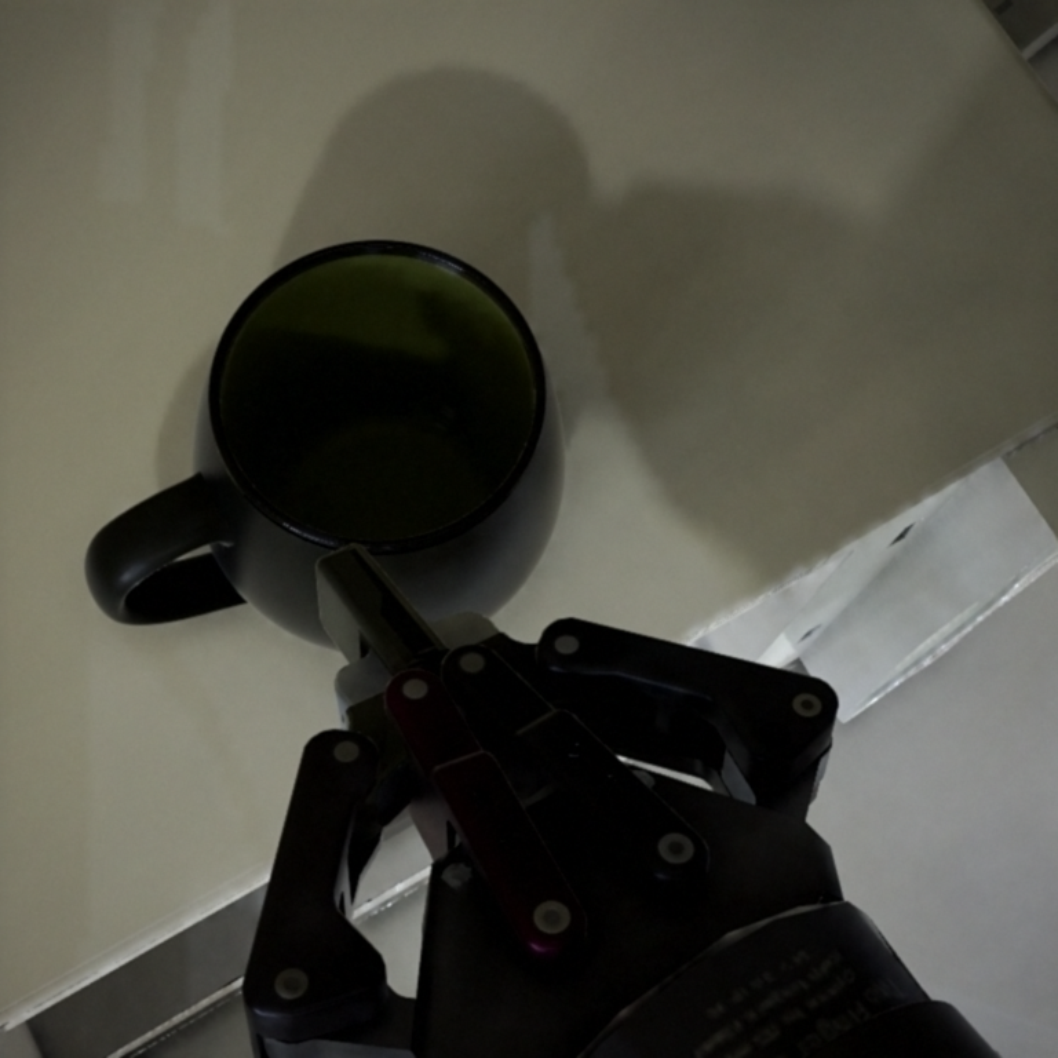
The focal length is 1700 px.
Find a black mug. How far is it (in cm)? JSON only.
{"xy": [364, 347], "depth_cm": 52.2}
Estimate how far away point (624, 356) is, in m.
0.564
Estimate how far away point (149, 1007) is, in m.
0.732
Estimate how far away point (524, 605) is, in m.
0.535
